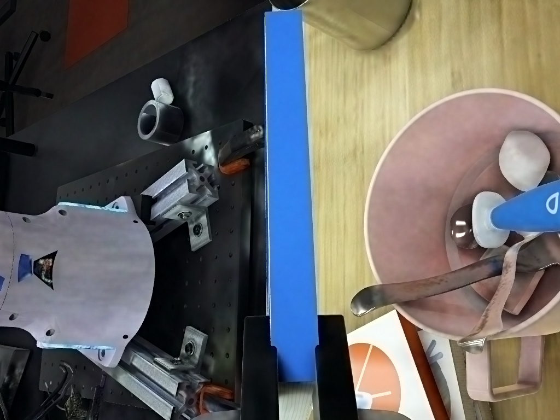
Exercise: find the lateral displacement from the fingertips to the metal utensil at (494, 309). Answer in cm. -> Best guess: 9.8 centimetres to the right.
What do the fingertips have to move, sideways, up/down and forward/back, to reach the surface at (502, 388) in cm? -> Estimate: 11.0 centimetres to the right, 14.0 centimetres down and 11.9 centimetres forward.
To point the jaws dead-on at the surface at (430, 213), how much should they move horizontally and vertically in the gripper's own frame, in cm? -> To center the surface at (430, 213) on the tool axis, the gripper moves 9.1 centimetres to the right and 9.9 centimetres down.
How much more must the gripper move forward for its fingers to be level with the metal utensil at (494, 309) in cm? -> 12.1 centimetres more.
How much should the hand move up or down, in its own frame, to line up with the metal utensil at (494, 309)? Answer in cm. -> The gripper's vertical error to the metal utensil at (494, 309), expressed in its own frame, is 9.0 centimetres down.
